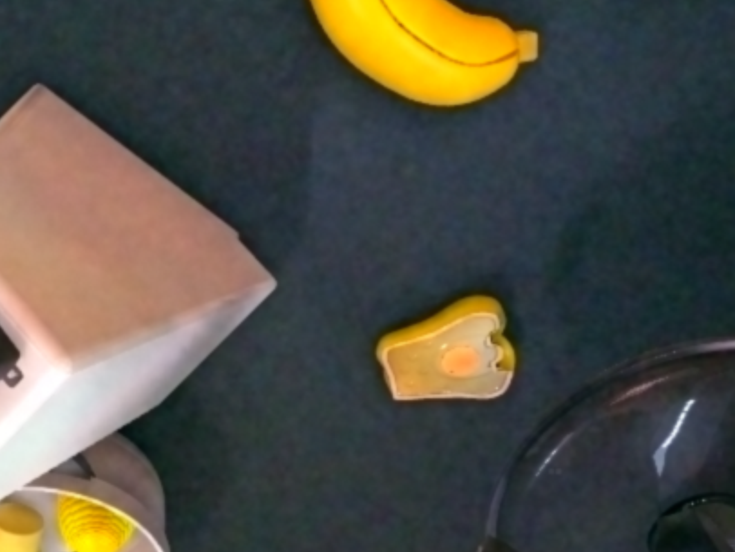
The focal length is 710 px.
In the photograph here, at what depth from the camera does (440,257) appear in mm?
308

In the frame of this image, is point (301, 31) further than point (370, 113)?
No

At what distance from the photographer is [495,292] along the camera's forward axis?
324 millimetres

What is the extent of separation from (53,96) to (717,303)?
313 millimetres

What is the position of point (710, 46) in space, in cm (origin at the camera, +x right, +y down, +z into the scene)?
(13.6, -9.1, 28.9)

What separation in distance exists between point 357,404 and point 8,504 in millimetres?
165

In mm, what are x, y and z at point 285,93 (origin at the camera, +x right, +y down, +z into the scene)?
(-30, -67, 258)

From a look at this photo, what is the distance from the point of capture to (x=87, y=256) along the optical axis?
173 millimetres

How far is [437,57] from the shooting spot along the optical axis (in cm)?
23.0

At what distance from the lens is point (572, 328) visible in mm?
345

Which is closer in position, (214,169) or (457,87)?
(457,87)

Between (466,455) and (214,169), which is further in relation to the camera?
(466,455)

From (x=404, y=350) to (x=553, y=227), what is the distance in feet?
0.276

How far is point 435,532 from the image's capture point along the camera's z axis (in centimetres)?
39.6

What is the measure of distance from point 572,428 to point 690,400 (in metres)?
0.032

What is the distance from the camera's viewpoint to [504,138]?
0.943ft

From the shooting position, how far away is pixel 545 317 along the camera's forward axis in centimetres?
33.8
